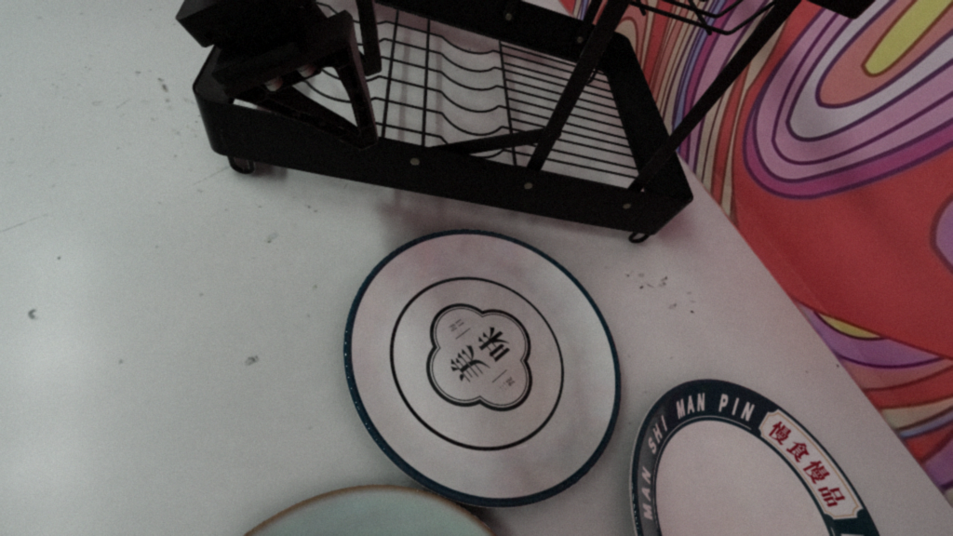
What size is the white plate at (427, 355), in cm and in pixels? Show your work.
Actual span ~ 19.5 cm
Opposite edges: (377, 264), (587, 473)
Span in pixels = sqrt((587 - 377)**2 + (473 - 264)**2) = 296 px
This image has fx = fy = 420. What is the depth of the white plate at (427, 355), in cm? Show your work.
Distance from the camera = focal length * actual span / span in pixels = 420 * 19.5 / 296 = 27.7 cm
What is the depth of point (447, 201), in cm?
38.9
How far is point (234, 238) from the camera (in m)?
0.308
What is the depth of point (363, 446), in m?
0.259
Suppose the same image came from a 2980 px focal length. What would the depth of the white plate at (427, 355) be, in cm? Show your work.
Distance from the camera = focal length * actual span / span in pixels = 2980 * 19.5 / 296 = 196.3 cm
